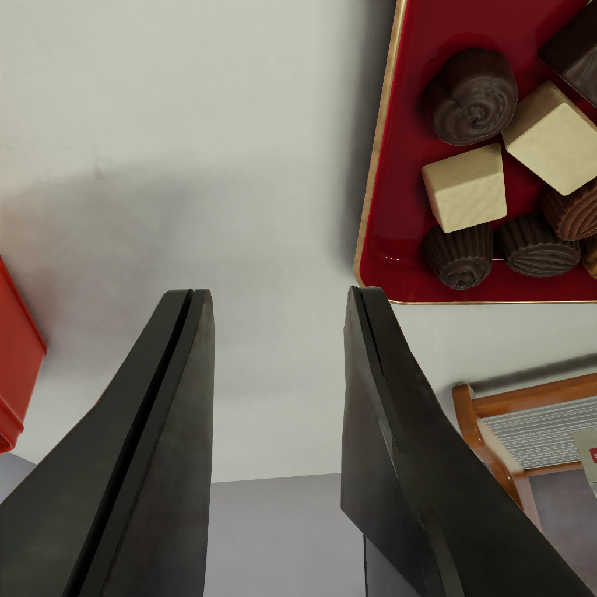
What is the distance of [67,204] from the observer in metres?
0.203

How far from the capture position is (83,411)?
378mm

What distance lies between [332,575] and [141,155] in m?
0.447

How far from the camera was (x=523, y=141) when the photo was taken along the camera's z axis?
16.0 centimetres

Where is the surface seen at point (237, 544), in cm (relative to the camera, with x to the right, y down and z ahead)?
(-6.3, 25.6, 51.6)

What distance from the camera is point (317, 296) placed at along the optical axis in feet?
0.851

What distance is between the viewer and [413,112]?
0.546 ft

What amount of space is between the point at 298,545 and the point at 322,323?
324 mm

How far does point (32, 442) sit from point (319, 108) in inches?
15.80

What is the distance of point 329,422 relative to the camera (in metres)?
0.407

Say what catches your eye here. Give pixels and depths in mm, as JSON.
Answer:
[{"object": "white chocolate", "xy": [561, 158], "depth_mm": 167}, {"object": "dark chocolate", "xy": [449, 102], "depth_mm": 149}]

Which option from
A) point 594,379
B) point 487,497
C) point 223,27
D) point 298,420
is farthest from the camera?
point 298,420

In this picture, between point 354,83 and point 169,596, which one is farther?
point 354,83

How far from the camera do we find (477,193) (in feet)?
0.586

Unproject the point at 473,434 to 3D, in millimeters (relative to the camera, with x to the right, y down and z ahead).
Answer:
(116, 90, 328)

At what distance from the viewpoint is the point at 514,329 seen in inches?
11.47

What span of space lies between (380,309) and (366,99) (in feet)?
0.374

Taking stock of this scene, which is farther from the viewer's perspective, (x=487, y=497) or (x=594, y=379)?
(x=594, y=379)
